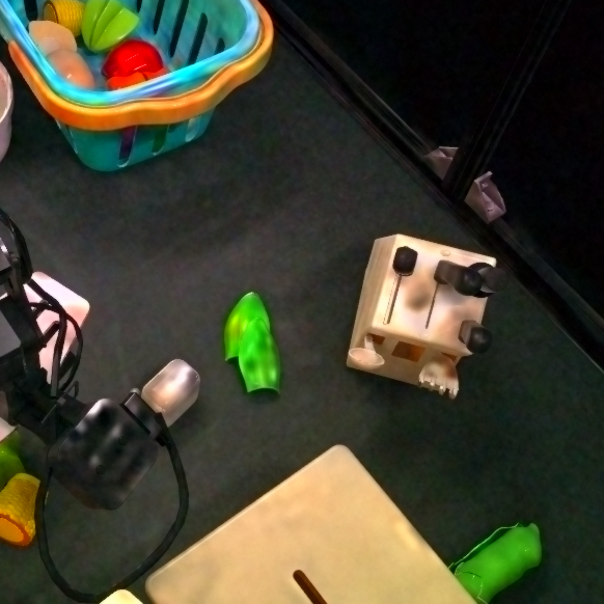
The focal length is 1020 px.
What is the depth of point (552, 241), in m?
0.80
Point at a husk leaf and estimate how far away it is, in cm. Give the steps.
Pixel: (259, 342)
Edge pixels: (238, 355), (279, 355)
Apparent size = 279 - 238 = 41 px
Physical size: about 3.2 cm
Distance from the camera = focal length * physical size / apparent size = 1020 * 3.2 / 41 = 79.6 cm
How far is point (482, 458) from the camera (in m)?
0.74
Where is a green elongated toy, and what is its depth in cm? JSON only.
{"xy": [487, 577], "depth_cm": 66.1}
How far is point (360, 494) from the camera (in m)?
0.61
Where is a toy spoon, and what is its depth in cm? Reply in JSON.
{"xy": [366, 363], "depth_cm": 67.5}
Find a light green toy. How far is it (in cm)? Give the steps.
Pixel: (106, 23)
Edge pixels: (86, 45), (120, 3)
Apparent size = sqrt((120 - 86)^2 + (45 - 3)^2) = 54 px
Physical size: about 4.8 cm
Distance from the camera = focal length * physical size / apparent size = 1020 * 4.8 / 54 = 90.7 cm
